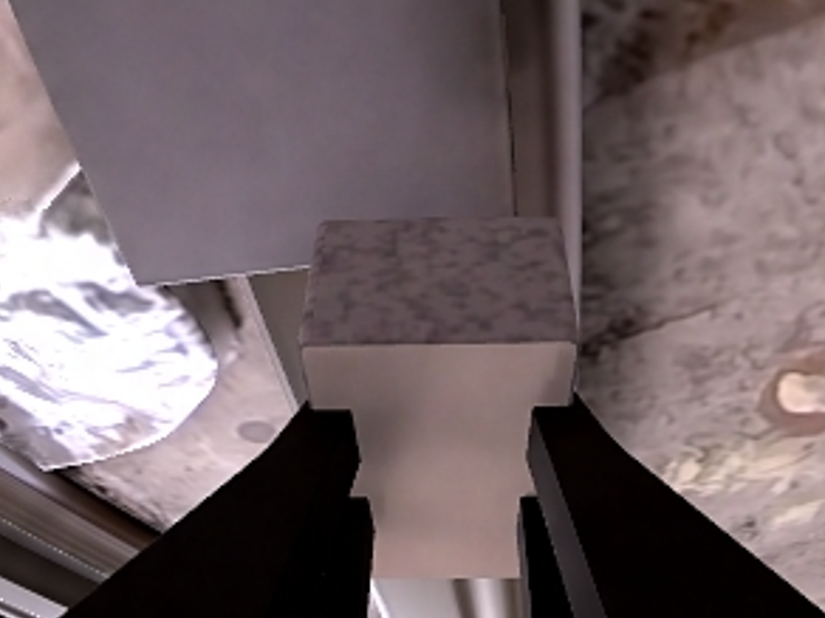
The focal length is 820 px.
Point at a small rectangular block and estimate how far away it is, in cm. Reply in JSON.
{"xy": [453, 376], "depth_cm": 8.9}
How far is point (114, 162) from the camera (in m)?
0.122
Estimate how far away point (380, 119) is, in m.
0.119
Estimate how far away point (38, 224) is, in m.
0.204
